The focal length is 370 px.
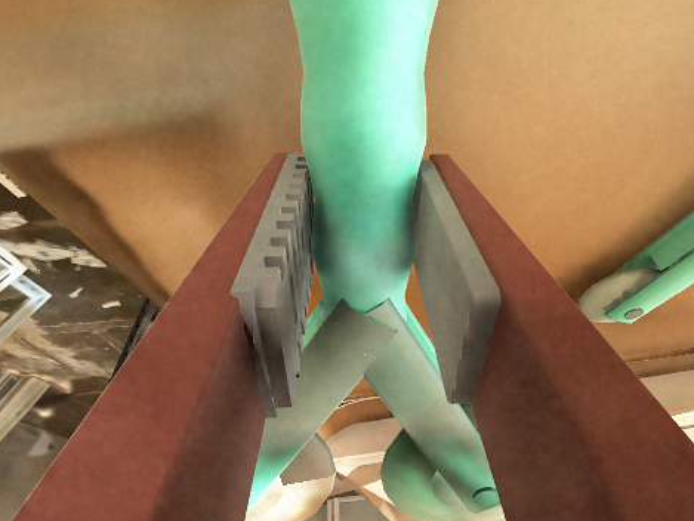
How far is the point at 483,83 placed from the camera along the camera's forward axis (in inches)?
3.47

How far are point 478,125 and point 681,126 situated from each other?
0.06 meters

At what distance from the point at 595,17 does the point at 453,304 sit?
7.9 centimetres

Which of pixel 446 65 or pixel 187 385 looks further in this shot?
pixel 446 65

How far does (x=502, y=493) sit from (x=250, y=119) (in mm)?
93

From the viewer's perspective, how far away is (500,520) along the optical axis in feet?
0.35

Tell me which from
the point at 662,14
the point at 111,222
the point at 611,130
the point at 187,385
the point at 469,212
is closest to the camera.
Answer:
the point at 187,385

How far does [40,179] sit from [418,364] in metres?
0.11

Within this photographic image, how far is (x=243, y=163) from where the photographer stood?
10.6cm

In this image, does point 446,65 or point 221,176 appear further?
point 221,176

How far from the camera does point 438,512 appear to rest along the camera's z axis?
0.344ft

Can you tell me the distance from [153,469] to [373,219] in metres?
0.05

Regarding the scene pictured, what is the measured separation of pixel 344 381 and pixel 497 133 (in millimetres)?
75

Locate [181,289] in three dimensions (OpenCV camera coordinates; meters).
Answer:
(-0.016, 0.003, 0.037)

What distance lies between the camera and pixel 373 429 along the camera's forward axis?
246 millimetres

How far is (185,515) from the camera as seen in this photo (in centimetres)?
2.5

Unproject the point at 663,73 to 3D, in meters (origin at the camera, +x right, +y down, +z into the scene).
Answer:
(0.078, -0.046, 0.085)

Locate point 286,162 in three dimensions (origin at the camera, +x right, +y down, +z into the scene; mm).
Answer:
(-10, -17, 65)

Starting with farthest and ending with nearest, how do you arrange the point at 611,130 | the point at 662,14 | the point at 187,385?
the point at 611,130 > the point at 662,14 > the point at 187,385

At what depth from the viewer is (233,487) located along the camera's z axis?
0.111 feet

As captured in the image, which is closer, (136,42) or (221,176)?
(136,42)

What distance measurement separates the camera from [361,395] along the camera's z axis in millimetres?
232

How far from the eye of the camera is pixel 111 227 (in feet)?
0.41
